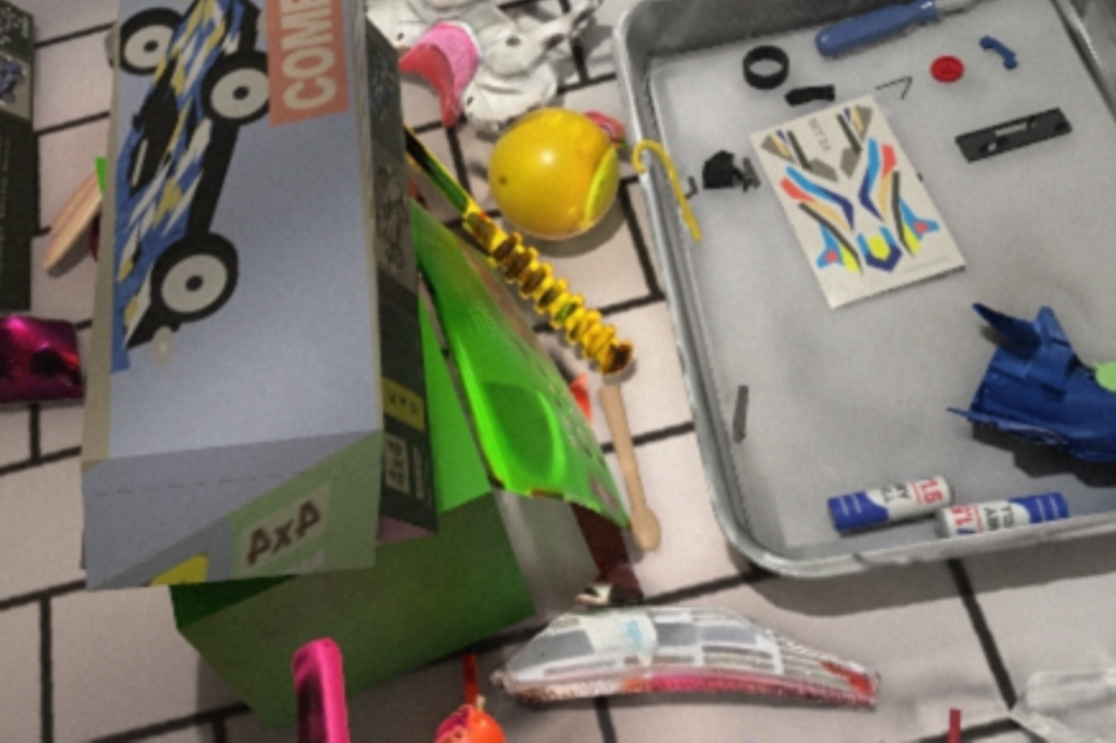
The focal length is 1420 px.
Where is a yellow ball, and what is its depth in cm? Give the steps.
Location: (580, 172)
Endpoints: (508, 127), (599, 219)
Size in the image = √((599 − 508)² + (219 − 127)²) = 129 px
Actual size ≈ 6.0 cm
Distance = focal length × actual size ÷ size in the image = 1420 × 6.0 ÷ 129 = 66.0 cm
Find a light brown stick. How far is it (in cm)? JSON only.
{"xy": [644, 522], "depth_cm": 59.8}
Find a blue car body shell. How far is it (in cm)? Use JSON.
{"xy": [1027, 407], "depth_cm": 58.3}
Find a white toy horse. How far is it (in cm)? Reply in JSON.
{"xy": [489, 62], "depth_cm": 71.2}
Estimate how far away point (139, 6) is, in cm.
56.5
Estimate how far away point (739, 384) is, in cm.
62.9
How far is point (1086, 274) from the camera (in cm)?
62.5
